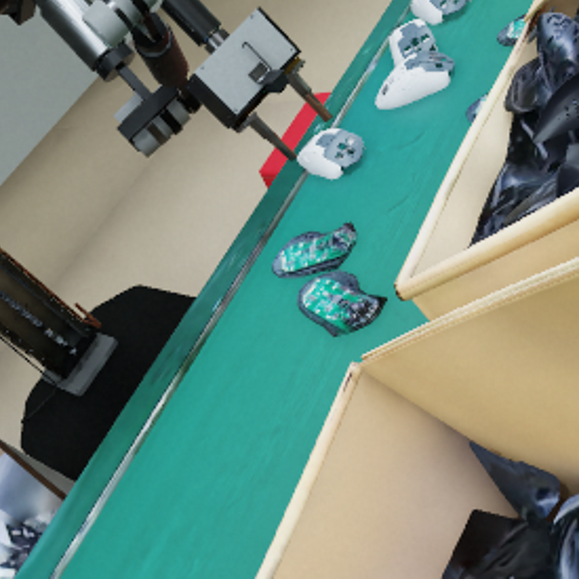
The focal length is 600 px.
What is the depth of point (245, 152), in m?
2.474
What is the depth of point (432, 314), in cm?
45.0
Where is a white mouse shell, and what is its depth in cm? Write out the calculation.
Location: (318, 152)
Opposite edges: (311, 174), (353, 132)
Size in the image = sqrt((353 - 311)**2 + (174 - 132)**2) = 59 px
Physical size ~ 8.0 cm
Distance from the camera = focal length * physical size / size in the image = 600 * 8.0 / 59 = 81.4 cm
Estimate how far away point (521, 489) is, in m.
0.421
